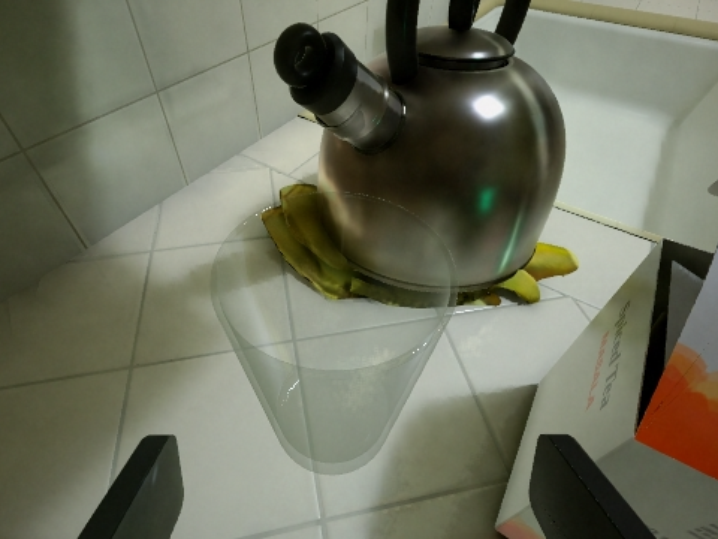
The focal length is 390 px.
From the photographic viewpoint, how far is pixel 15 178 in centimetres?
25.1

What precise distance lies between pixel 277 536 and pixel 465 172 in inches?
8.65

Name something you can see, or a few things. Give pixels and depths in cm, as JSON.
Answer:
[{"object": "clear drinking glass", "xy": [325, 268], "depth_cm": 19.4}, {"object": "kettle lid", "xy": [470, 56], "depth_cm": 23.7}]

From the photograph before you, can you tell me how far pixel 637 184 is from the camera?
29.09 inches

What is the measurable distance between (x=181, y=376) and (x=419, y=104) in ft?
0.737

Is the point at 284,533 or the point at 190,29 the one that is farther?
the point at 190,29

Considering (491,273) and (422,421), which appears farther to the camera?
(491,273)

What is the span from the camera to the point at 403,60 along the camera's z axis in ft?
0.748

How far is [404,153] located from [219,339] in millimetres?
174

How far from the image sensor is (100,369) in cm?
24.5

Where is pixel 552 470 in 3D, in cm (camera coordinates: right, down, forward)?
(4.2, 4.4, 8.9)

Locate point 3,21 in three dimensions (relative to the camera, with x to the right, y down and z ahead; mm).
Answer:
(-207, -144, 214)

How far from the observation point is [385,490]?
21.1cm

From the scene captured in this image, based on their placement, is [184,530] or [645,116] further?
[645,116]

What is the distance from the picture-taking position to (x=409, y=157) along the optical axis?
0.235 meters

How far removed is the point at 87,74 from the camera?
263 millimetres

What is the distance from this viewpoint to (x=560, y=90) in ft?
3.136

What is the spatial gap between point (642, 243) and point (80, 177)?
470 mm
